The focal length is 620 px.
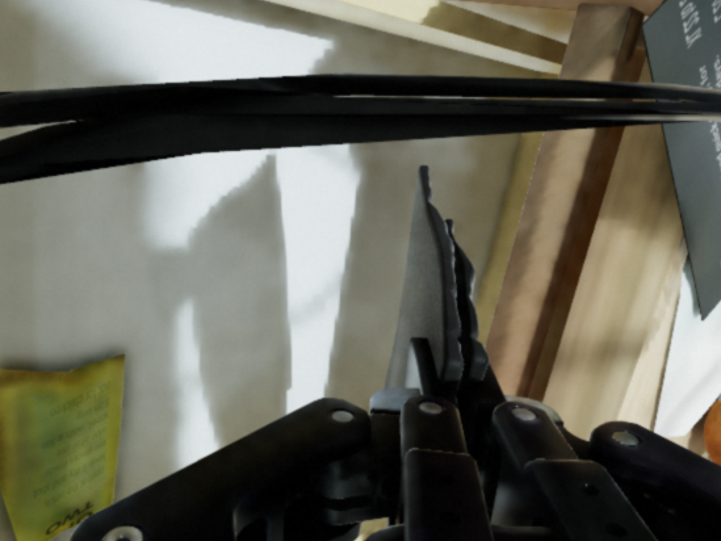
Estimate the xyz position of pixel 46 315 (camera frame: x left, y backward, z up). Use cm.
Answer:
(14.5, -28.1, -2.1)

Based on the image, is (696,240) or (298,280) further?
(298,280)

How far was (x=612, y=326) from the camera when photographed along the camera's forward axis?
23.3cm

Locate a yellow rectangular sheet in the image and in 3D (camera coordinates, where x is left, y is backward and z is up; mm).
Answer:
(76,477), at (146, -311, -106)

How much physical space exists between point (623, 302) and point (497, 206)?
0.310 metres

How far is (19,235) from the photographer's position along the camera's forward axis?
26.1 centimetres

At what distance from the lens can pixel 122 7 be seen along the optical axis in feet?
0.851

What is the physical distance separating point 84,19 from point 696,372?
294 mm

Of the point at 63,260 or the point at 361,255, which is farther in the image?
the point at 361,255

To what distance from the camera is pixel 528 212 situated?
0.321 meters

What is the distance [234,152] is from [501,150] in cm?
25.8

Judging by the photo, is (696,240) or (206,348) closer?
(696,240)

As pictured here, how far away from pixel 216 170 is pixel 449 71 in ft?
0.626

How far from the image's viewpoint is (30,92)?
0.057 m

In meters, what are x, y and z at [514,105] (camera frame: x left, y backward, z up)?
(-0.018, -0.073, 0.019)

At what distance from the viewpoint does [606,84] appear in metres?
0.076

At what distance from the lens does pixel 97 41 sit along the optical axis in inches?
10.12

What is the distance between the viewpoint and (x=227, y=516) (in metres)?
0.088
